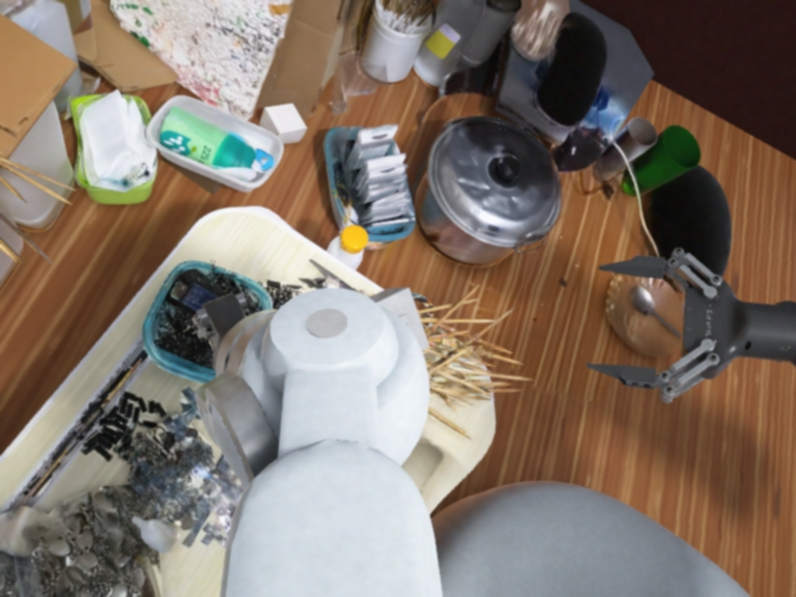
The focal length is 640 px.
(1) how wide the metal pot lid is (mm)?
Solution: 236 millimetres
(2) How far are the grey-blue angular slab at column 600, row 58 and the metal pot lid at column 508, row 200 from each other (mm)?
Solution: 471 millimetres
